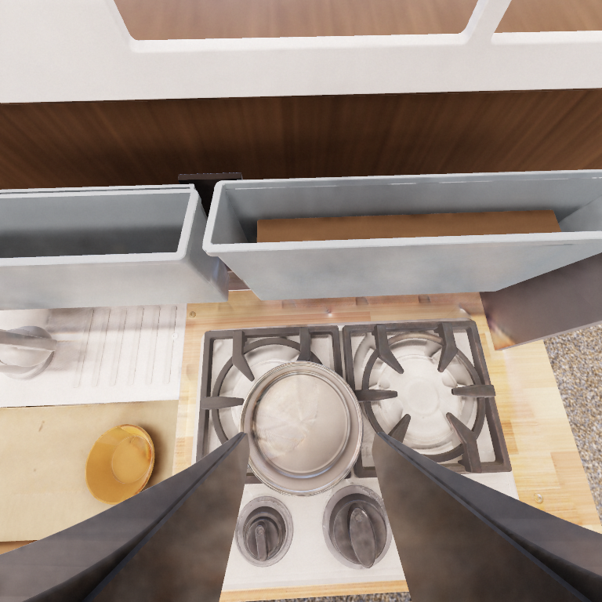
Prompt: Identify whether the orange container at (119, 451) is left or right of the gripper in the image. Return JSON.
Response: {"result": "left"}

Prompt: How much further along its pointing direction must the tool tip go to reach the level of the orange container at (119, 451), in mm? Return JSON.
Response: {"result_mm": 145}

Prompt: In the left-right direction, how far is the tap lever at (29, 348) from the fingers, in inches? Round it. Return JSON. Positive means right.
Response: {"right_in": -9}

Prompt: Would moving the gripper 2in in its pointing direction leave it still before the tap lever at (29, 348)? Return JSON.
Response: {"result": true}

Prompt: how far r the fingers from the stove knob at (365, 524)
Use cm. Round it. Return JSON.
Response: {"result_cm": 18}

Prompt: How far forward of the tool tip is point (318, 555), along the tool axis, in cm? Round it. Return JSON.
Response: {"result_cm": 3}

